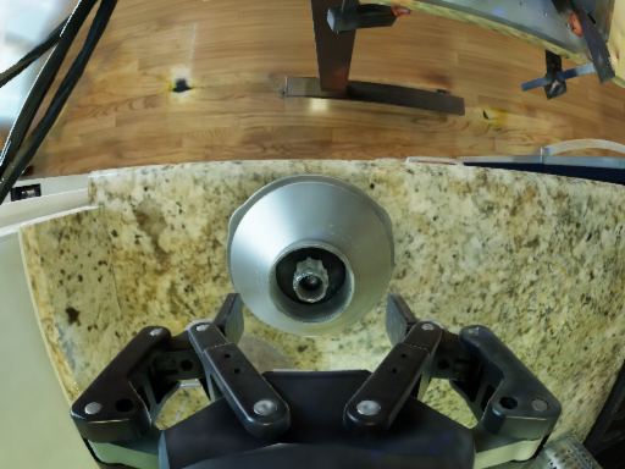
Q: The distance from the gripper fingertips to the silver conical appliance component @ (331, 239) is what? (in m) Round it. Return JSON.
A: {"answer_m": 0.05}
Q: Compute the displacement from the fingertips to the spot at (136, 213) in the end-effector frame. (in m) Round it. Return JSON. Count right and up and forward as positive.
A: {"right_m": -0.17, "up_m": 0.03, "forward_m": 0.11}
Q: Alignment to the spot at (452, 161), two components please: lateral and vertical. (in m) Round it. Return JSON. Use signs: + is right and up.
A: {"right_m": 0.17, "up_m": 0.08}
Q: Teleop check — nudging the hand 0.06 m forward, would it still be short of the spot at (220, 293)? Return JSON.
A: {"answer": true}
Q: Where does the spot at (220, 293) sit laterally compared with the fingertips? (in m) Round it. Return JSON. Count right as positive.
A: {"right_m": -0.09}
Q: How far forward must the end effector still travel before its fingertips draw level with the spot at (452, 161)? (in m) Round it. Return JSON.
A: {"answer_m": 0.22}
